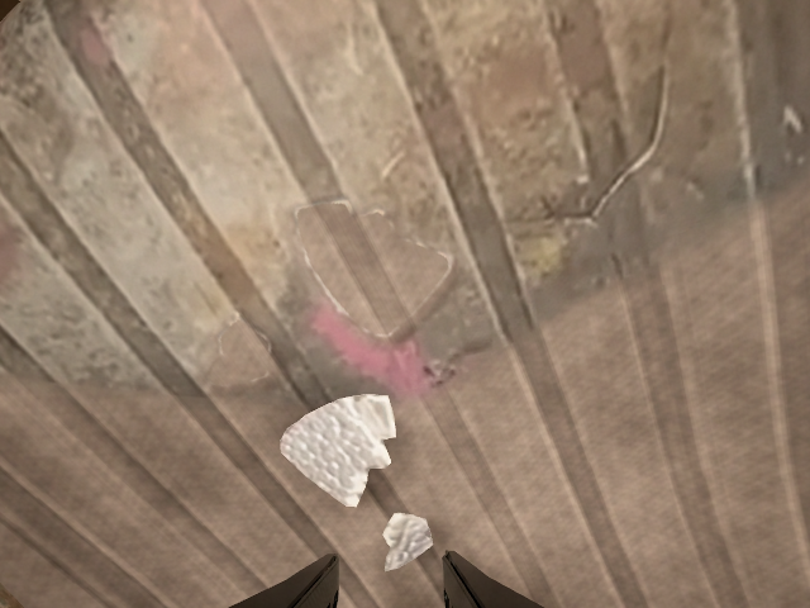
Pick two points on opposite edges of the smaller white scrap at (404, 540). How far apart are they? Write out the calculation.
Physical size ~ 1.8 cm
Endpoints: (387, 542), (431, 539)
Size in the image = sqrt((431 - 387)**2 + (542 - 539)**2) = 44 px
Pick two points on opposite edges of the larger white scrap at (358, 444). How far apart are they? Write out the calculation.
Physical size ~ 3.4 cm
Endpoints: (314, 410), (386, 467)
Size in the image = sqrt((386 - 314)**2 + (467 - 410)**2) = 92 px
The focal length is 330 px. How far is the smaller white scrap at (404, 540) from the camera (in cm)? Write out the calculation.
Distance from the camera = focal length * physical size / size in the image = 330 * 1.8 / 44 = 13.5 cm
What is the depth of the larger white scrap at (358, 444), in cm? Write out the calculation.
Distance from the camera = focal length * physical size / size in the image = 330 * 3.4 / 92 = 12.2 cm
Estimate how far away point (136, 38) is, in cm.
9.7
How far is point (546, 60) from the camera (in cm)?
9.8
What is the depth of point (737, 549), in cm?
16.3
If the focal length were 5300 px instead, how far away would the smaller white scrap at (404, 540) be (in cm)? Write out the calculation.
Distance from the camera = focal length * physical size / size in the image = 5300 * 1.8 / 44 = 216.8 cm
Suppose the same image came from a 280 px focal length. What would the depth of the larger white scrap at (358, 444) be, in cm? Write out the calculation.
Distance from the camera = focal length * physical size / size in the image = 280 * 3.4 / 92 = 10.3 cm
